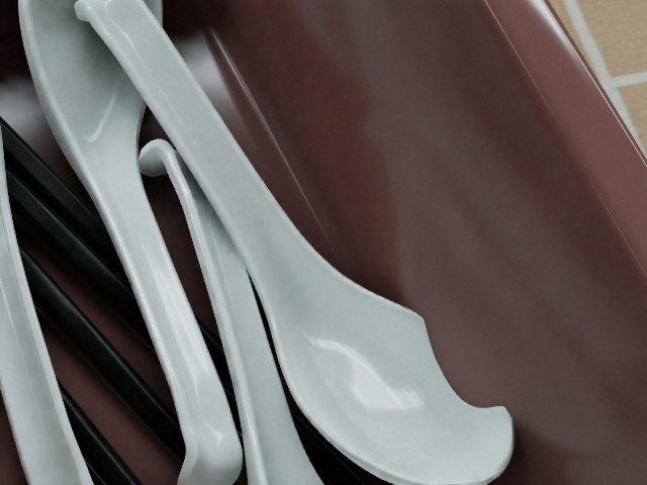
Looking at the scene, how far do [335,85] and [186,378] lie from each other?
3.03 inches

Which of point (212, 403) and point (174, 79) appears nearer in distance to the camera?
point (212, 403)

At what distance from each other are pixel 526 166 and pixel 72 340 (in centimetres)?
11.3

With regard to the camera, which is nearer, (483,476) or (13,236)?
(483,476)

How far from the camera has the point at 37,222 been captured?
48.2 centimetres

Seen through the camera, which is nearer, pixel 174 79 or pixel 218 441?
pixel 218 441

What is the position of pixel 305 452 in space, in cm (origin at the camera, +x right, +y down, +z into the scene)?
(-0.4, 4.5, 45.8)

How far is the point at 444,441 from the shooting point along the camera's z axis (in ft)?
1.493

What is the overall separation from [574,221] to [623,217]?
0.013 metres

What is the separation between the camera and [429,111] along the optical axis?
450 mm

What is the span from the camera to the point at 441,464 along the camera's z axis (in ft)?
1.468

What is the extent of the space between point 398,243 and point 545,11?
0.070 m

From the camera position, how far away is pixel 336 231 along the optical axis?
492 mm

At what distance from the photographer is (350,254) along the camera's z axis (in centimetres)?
48.9

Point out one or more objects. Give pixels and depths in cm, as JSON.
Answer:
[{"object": "black chopstick", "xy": [130, 393], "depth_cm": 46.1}, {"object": "white spoon", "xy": [96, 95], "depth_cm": 50.8}]

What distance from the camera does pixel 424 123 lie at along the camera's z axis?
0.452 m

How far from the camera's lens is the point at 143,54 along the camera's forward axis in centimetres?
49.6

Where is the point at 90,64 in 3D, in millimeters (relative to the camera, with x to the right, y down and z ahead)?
(-56, -43, 511)
